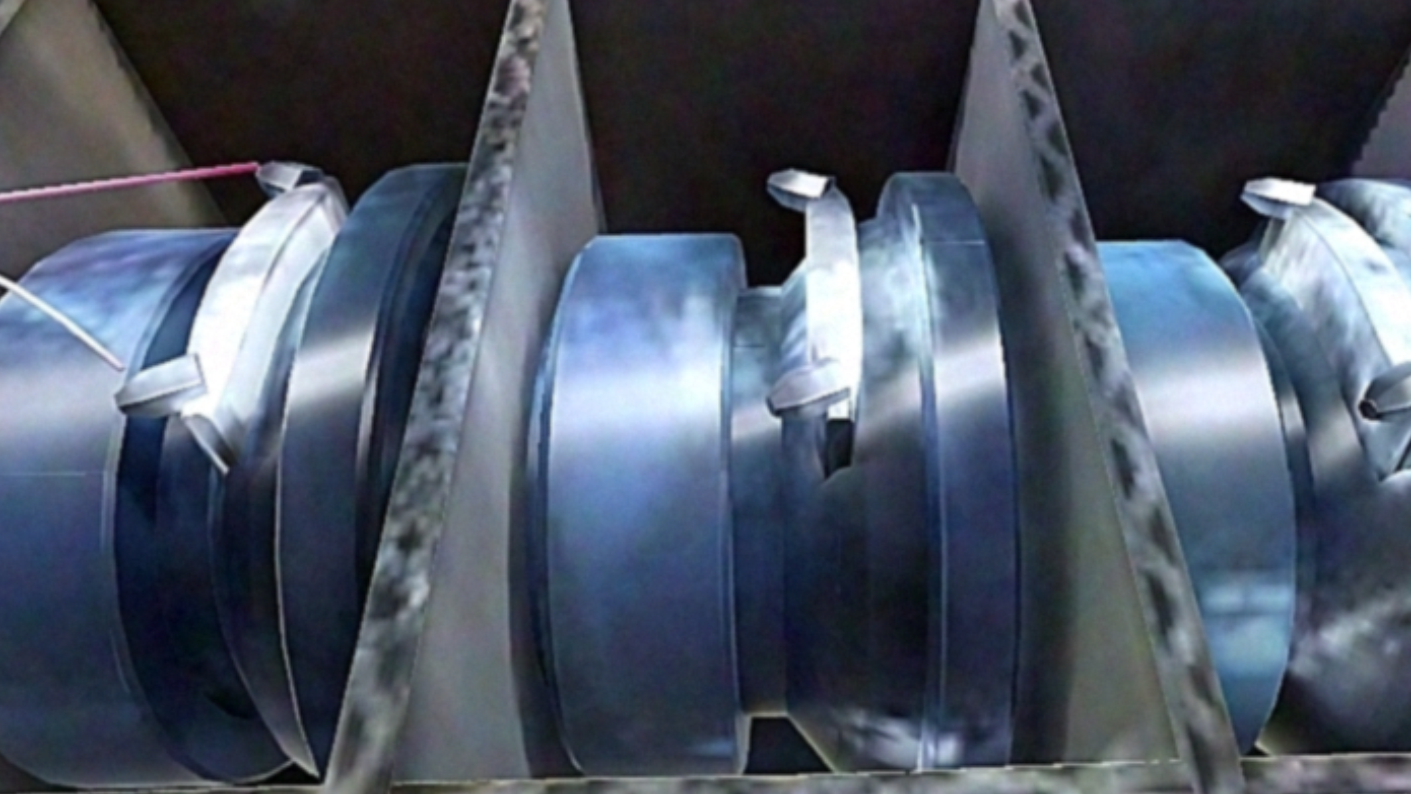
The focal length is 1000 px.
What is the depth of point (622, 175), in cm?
11.0
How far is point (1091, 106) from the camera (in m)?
0.10
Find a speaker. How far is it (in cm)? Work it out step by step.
Pixel: (772, 539)
Edge pixels: (525, 480), (1016, 466)
Span in the image = √((1016 - 525)² + (480 - 466)²) = 491 px
Actual span ≈ 3.4 cm
Depth = focal length · actual span / span in the image = 1000 · 3.4 / 491 = 6.9 cm
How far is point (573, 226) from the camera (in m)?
0.10
